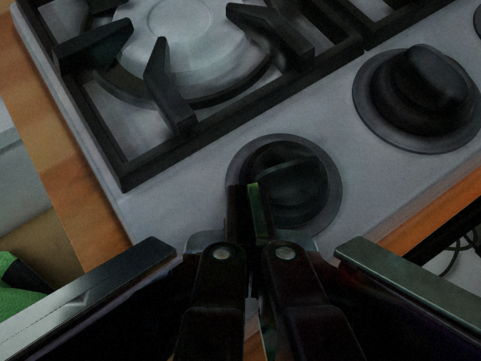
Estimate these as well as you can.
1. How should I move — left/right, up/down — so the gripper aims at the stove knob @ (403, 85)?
7.0 centimeters right and 3.8 centimeters up to line up with the stove knob @ (403, 85).
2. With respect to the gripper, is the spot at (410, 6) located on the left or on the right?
right
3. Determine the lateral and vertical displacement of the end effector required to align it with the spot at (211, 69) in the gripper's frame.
1.5 centimeters left and 4.1 centimeters up in the end effector's frame.
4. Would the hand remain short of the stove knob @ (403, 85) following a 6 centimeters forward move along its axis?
No
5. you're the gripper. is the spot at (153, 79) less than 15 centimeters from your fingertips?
Yes
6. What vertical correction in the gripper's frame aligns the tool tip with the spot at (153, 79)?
The up/down move of the end effector in its own frame that lines it up with the spot at (153, 79) is 4.1 centimeters up.
